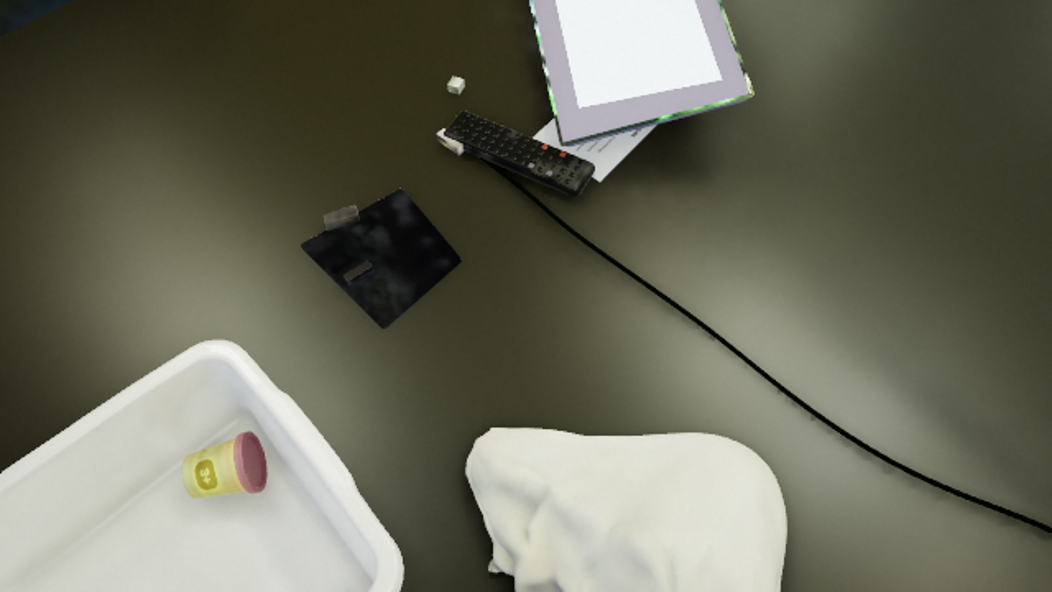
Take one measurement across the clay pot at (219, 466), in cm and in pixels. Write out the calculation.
True size: about 4.6 cm
Edge pixels: (182, 476), (234, 466)
Apparent size = sqrt((234 - 182)^2 + (476 - 466)^2) = 53 px
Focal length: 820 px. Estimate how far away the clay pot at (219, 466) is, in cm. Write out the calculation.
Distance = focal length * true size / apparent size = 820 * 4.6 / 53 = 71.2 cm
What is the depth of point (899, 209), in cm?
84.1
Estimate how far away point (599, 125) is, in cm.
84.2
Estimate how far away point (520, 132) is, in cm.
91.1
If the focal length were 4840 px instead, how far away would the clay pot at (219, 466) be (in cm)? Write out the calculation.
Distance = focal length * true size / apparent size = 4840 * 4.6 / 53 = 420.1 cm
